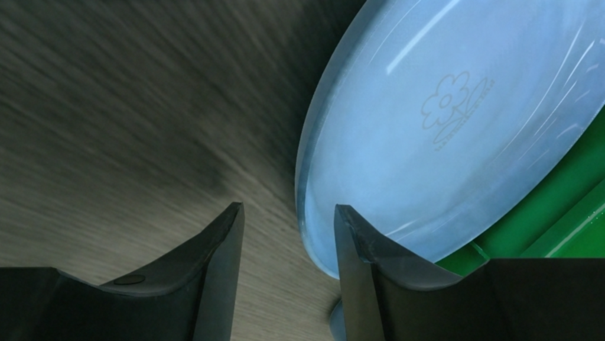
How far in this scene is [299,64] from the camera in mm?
136

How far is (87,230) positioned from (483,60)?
0.182 metres

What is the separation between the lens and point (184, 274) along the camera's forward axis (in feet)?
0.256

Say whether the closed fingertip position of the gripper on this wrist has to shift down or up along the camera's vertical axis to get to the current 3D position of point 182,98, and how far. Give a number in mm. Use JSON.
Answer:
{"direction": "up", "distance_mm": 33}

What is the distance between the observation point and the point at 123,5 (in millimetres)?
98

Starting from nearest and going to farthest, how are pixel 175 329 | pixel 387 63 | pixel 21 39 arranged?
pixel 175 329, pixel 21 39, pixel 387 63

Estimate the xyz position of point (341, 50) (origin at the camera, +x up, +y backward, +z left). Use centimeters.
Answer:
(3.5, -11.3, -1.2)

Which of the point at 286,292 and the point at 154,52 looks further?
the point at 286,292

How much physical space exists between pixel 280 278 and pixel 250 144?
101 mm

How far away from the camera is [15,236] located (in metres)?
0.122

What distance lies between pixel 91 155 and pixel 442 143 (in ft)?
0.547

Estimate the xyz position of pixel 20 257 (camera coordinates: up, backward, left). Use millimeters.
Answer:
(-29, -128, 95)

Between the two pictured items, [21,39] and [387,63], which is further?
[387,63]

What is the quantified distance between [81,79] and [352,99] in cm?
9.4

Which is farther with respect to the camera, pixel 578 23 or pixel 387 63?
pixel 578 23

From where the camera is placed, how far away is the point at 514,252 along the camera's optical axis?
24.2 cm

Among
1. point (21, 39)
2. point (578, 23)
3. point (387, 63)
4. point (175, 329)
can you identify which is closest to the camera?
point (175, 329)

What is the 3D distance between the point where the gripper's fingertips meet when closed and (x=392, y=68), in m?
0.065

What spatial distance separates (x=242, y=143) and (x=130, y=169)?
0.131 ft

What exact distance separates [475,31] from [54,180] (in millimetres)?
170

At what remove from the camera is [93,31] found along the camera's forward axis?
0.323 feet

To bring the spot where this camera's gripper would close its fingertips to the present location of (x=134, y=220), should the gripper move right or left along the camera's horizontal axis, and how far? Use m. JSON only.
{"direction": "left", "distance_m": 0.059}

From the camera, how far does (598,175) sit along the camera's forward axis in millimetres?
230

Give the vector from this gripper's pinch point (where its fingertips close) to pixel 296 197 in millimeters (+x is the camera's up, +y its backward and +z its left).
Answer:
(0, 7, -2)

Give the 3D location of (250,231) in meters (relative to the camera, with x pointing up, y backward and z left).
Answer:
(-0.028, -0.178, 0.024)

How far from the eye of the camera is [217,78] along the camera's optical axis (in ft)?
0.405

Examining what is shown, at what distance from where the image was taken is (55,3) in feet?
0.299
